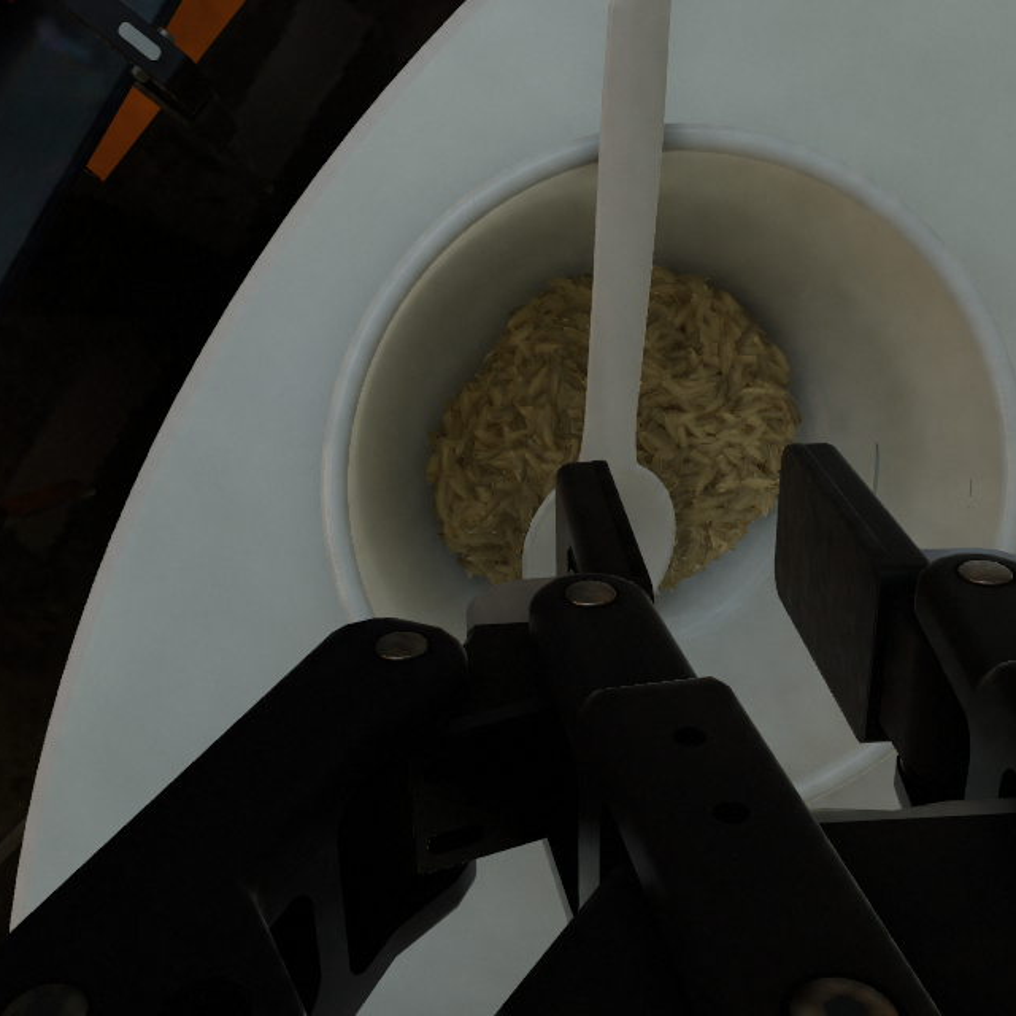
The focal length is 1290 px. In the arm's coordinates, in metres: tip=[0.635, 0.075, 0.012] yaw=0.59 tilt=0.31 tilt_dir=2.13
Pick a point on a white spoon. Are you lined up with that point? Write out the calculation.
White spoon: at (608, 423)
Going straight down, the gripper lands at: (602, 469)
Offset right in the picture ≈ 0.000 m
Offset up in the picture ≈ 0.009 m
Picture right, in the arm's axes = (cos(yaw), sin(yaw)) = (cos(0.59), sin(0.59)) = (0.831, 0.556)
Picture up, in the arm's axes = (-sin(yaw), cos(yaw)) = (-0.556, 0.831)
Move = offset right × picture right + offset up × picture up = 0.000 × (0.831, 0.556) + 0.009 × (-0.556, 0.831) = (-0.005, 0.007) m
Target = tip + move = (0.635, 0.075) + (-0.005, 0.007) = (0.630, 0.082) m
Length of the move = √((-0.005)² + 0.007²) = 0.009 m
Lined up (within 0.02 m)? 0.009 < 0.02, so yes
